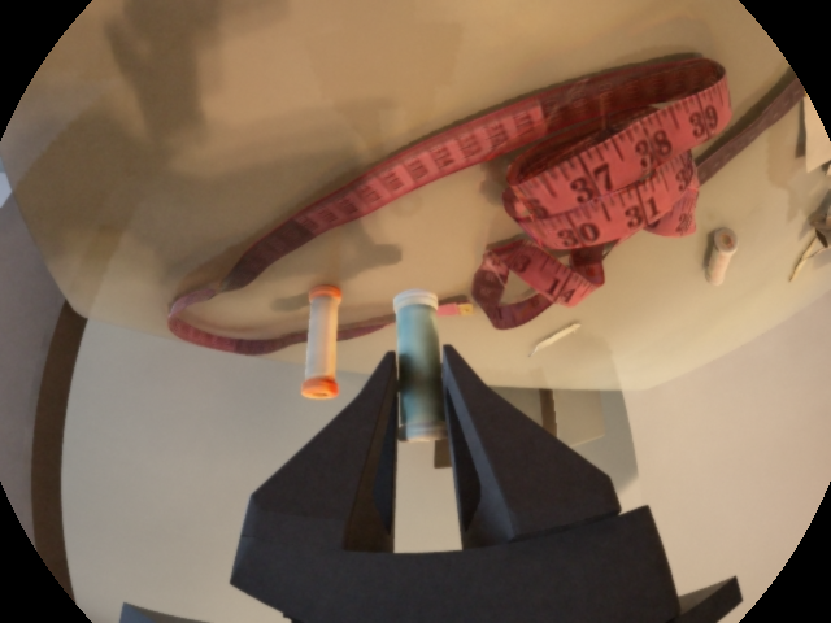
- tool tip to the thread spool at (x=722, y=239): 22 cm
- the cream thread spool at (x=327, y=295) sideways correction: left: 5 cm
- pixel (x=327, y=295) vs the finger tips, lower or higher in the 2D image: higher
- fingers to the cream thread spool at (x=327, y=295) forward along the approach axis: 5 cm
